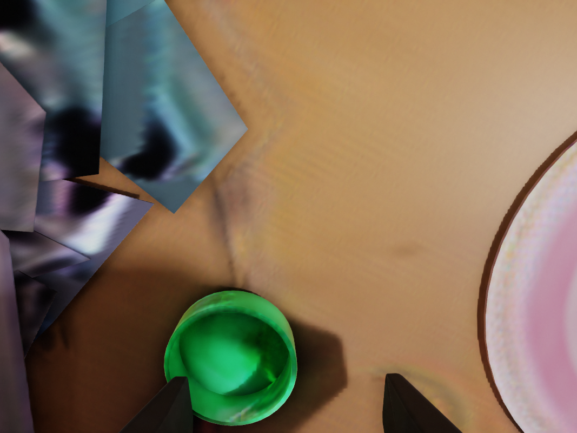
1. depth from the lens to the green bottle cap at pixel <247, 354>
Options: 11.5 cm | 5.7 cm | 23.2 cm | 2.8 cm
11.5 cm
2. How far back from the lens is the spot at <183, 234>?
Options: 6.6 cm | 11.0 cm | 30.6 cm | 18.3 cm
11.0 cm
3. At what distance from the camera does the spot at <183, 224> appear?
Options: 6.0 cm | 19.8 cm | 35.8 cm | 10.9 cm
10.9 cm
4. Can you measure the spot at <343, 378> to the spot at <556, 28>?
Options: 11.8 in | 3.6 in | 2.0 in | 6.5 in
3.6 in
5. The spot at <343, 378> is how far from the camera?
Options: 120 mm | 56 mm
120 mm
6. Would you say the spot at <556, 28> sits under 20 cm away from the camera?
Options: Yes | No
Yes
